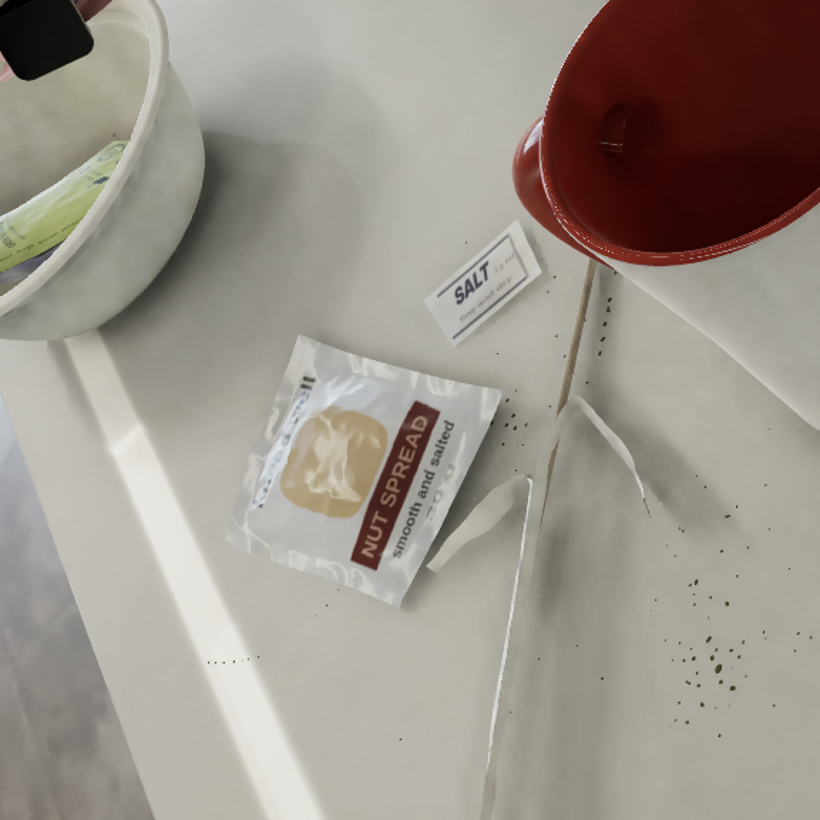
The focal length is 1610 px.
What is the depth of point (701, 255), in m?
0.32
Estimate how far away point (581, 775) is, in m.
0.41
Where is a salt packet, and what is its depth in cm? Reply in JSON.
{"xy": [516, 265], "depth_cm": 50.1}
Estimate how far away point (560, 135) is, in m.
0.36
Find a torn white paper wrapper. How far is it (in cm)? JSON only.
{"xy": [471, 530], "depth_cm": 44.4}
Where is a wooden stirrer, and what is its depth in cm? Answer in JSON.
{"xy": [570, 362], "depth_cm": 46.3}
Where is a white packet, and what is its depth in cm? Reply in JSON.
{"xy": [383, 442], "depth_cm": 48.6}
